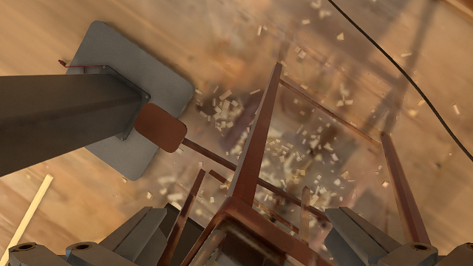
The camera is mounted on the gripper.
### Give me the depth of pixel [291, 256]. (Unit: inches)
10.5 inches.

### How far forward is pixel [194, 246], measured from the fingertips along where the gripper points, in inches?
3.1 inches.

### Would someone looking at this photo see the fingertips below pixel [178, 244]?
No.

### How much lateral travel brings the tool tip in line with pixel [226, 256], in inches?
Left by 0.4 inches.

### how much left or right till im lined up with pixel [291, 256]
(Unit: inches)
Right by 1.4 inches.

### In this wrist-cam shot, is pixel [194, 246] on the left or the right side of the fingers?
Left.

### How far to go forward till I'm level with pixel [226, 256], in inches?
1.1 inches.

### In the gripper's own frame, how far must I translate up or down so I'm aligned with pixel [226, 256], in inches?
Down by 1.3 inches.

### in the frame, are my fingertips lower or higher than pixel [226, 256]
Higher.

